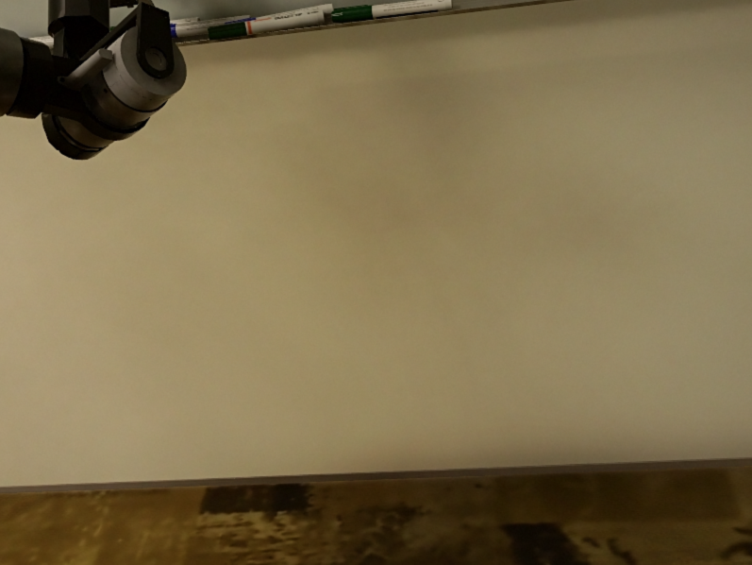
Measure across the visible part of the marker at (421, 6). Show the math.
Actual size ≈ 9.7 cm
Opposite edges: (371, 12), (452, 3)
Size in pixels = sqrt((452 - 371)^2 + (12 - 3)^2) = 81 px
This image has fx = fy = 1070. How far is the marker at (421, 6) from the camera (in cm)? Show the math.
Depth = focal length * actual size / size in pixels = 1070 * 9.7 / 81 = 128.1 cm
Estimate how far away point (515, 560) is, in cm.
160.7
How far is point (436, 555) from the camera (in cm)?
164.1
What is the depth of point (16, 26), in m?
1.405
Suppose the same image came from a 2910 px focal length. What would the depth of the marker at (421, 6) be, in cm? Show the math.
Depth = focal length * actual size / size in pixels = 2910 * 9.7 / 81 = 348.5 cm
